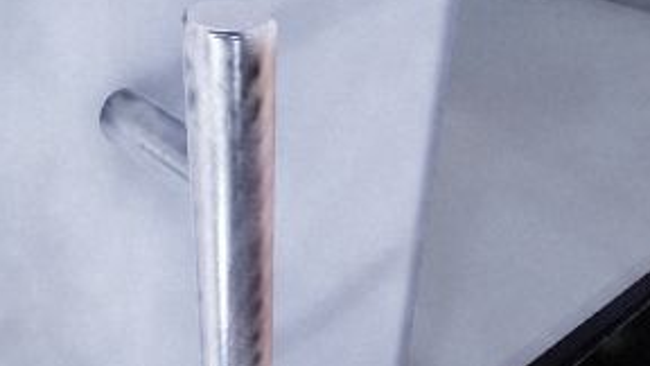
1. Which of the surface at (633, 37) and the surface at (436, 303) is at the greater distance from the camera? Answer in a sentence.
Of the surface at (633, 37) and the surface at (436, 303), the one sitting further away is the surface at (633, 37).
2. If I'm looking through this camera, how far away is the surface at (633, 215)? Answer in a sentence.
In this image, the depth of the surface at (633, 215) is roughly 437 mm.
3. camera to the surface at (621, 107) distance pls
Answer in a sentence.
The surface at (621, 107) lies at roughly 558 mm from the camera.
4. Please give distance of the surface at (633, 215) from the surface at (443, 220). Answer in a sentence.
A string stretched from the surface at (633, 215) to the surface at (443, 220) would measure 106 mm.
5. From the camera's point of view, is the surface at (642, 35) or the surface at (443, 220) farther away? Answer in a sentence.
Measured from the camera, the farther of the surface at (443, 220) and the surface at (642, 35) is the surface at (642, 35).
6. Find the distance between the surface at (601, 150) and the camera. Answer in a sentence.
The distance between the lens and the surface at (601, 150) is 501 mm.
